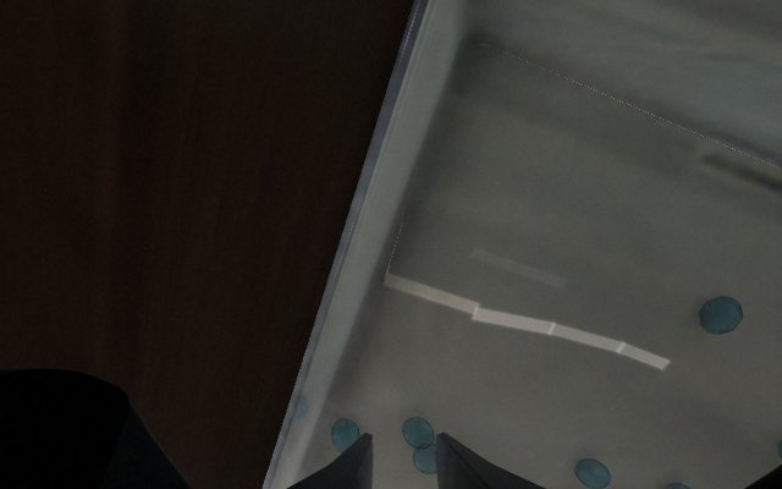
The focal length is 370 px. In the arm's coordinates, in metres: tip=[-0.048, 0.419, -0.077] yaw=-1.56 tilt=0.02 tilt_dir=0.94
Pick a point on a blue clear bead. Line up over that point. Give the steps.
Blue clear bead: pixel (422, 430)
Going straight down, the gripper lands at: (403, 410)
Error right in the image ≈ 0.006 m
Error up in the image ≈ -0.001 m
Image right, in the arm's axes = (cos(yaw), sin(yaw)) = (cos(-1.56), sin(-1.56)) = (0.011, -1.000)
Image up, in the arm's axes = (-sin(yaw), cos(yaw)) = (1.000, 0.011)
Move = error right × image right + error up × image up = 0.006 × (0.011, -1.000) + (-0.001) × (1.000, 0.011) = (-0.001, -0.006) m
Target = tip + move = (-0.048, 0.419) + (-0.001, -0.006) = (-0.049, 0.413) m
Length of the move = √((-0.001)² + (-0.006)²) = 0.006 m
Lined up to begin with (within 0.02 m)? 0.006 < 0.02, so yes
